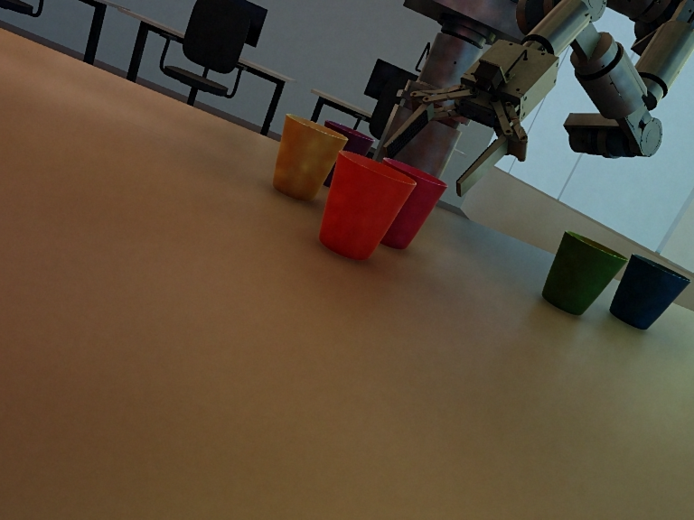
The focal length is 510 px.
- depth from camera for the blue plastic cup at pixel (648, 290)
- around 66.9 centimetres
- What's the distance from my viewpoint to the spot at pixel (642, 16)?
- around 100.9 centimetres
- Which has the larger distance to the camera, the yellow plastic cup at pixel (299, 158) or the red plastic cup at pixel (357, 201)?
- the yellow plastic cup
- Compute the depth of the green plastic cup at pixel (579, 276) in camera coordinates.
- around 59.6 centimetres
- the depth at the spot at pixel (323, 128)?
- around 63.4 centimetres
